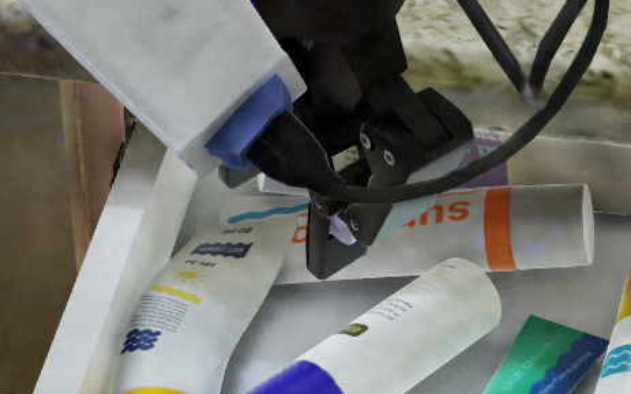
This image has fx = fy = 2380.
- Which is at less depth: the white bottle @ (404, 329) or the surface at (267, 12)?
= surface at (267, 12)
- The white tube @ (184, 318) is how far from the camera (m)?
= 0.903
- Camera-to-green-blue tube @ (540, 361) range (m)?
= 0.909
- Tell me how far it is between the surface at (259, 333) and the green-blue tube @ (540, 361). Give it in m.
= 0.112
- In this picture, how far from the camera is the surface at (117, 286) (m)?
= 0.882
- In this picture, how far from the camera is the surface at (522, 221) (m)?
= 0.927
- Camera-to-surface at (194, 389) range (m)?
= 0.874
